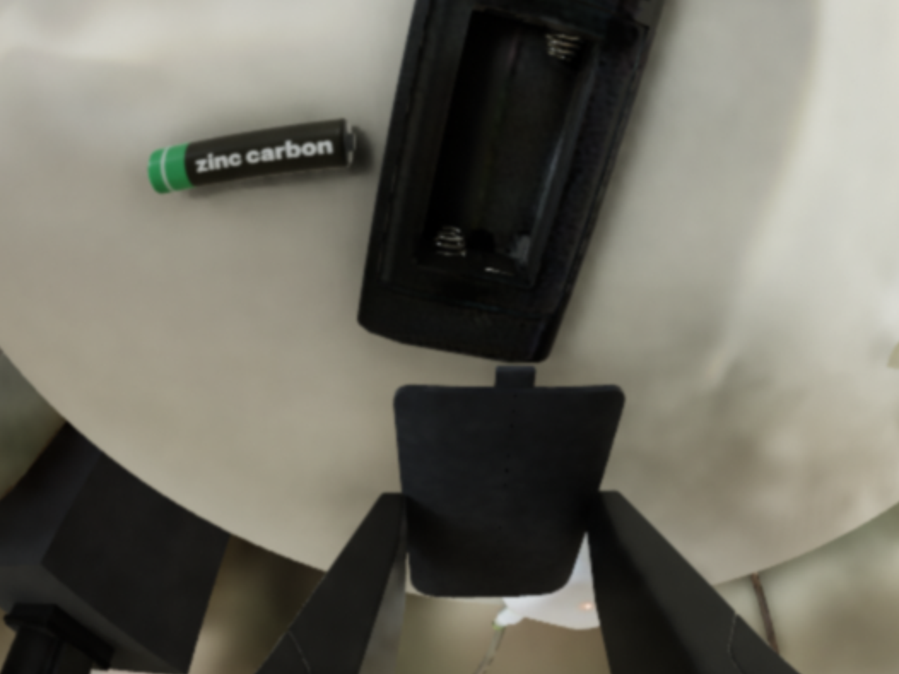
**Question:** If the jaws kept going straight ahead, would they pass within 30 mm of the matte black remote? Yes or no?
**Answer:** no

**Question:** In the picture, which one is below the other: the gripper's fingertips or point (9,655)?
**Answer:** point (9,655)

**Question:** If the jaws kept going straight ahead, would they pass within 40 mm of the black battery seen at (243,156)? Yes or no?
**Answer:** no

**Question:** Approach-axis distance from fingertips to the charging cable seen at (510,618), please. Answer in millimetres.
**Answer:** 50 mm

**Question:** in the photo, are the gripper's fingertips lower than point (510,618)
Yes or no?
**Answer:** no

